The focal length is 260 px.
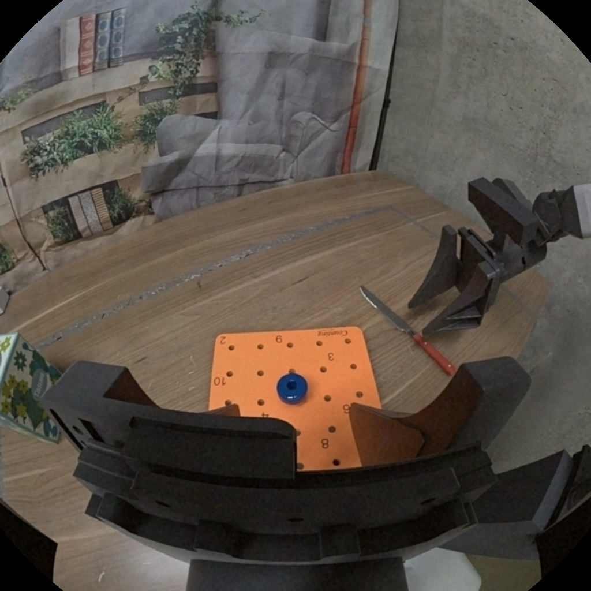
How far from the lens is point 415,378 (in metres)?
0.32

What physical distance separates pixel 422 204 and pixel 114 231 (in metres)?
0.87

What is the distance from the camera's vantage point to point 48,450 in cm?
20.2

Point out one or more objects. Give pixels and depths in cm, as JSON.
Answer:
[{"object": "blue peg toy", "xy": [289, 386], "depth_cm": 27.1}, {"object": "knife", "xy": [441, 360], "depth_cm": 32.1}]

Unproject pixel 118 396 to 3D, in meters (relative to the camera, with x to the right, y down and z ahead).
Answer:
(-0.040, 0.023, 0.046)

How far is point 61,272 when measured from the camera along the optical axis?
1.528 ft

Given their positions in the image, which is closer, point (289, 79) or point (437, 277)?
point (437, 277)

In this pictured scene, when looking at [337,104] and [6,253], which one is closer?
[6,253]

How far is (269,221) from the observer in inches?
22.82

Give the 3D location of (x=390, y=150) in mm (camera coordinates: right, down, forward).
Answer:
(350, -533, 809)

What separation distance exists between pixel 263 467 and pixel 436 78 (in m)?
0.93

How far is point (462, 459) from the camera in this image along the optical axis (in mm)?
34

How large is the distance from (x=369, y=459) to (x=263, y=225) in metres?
0.53

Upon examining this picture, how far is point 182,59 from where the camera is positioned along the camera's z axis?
13.42 inches

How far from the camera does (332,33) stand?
44.4cm

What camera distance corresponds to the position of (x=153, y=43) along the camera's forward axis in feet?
0.94

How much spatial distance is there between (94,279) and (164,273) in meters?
0.18

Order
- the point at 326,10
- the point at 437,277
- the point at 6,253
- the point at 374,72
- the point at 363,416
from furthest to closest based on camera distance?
1. the point at 374,72
2. the point at 326,10
3. the point at 6,253
4. the point at 437,277
5. the point at 363,416
